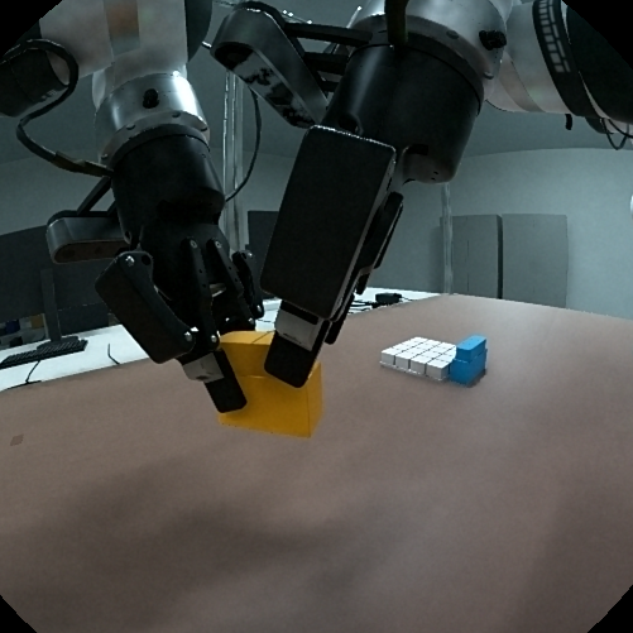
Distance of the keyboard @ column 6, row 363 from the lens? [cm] about 50.7cm
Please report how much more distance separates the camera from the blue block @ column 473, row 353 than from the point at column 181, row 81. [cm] about 25.2cm
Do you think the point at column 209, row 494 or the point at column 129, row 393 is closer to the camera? the point at column 209, row 494
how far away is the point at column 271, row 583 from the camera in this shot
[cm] about 12.2cm
